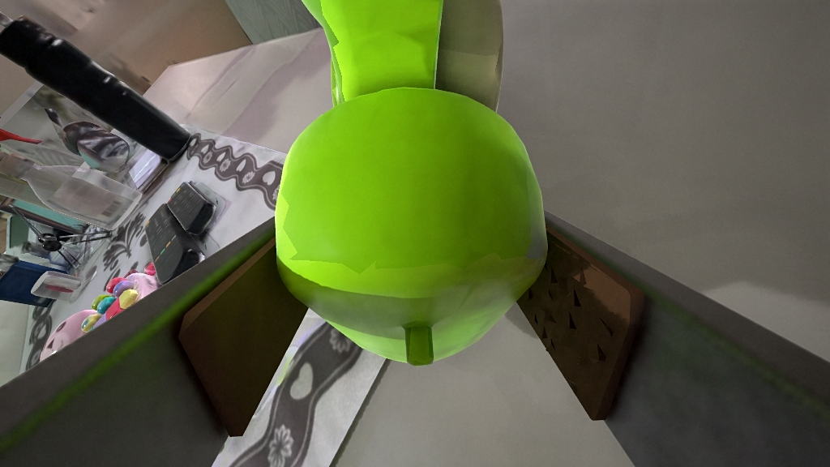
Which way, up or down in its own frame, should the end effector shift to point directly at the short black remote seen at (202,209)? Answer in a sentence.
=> For pointing at the short black remote seen at (202,209), the required vertical shift in gripper coordinates is down.
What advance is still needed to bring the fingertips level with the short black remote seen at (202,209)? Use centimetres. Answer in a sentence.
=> Along the gripper's pointing direction, the short black remote seen at (202,209) lies ahead of the fingertips by 27.2 centimetres.
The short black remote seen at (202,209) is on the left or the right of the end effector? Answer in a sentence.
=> From the hand's current position, the short black remote seen at (202,209) is to the left.
